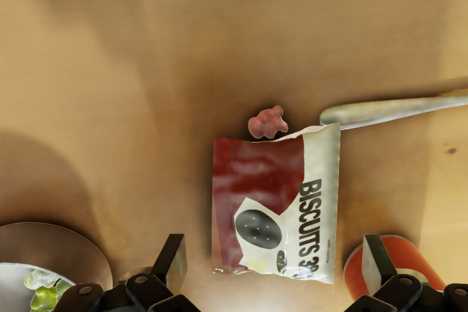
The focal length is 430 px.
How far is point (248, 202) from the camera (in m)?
0.223
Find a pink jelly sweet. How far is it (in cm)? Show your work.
Pixel: (267, 122)
Opposite edges: (249, 131), (282, 119)
Apparent size = sqrt((282 - 249)^2 + (131 - 119)^2) = 35 px
Actual size ≈ 1.9 cm
Distance from the camera = focal length * actual size / apparent size = 430 * 1.9 / 35 = 23.3 cm
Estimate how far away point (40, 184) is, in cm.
22.8
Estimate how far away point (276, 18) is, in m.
0.215
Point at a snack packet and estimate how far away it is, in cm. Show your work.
Pixel: (256, 187)
Opposite edges: (212, 199), (337, 203)
Apparent size = sqrt((337 - 212)^2 + (203 - 199)^2) = 125 px
Actual size ≈ 6.6 cm
Distance from the camera = focal length * actual size / apparent size = 430 * 6.6 / 125 = 22.7 cm
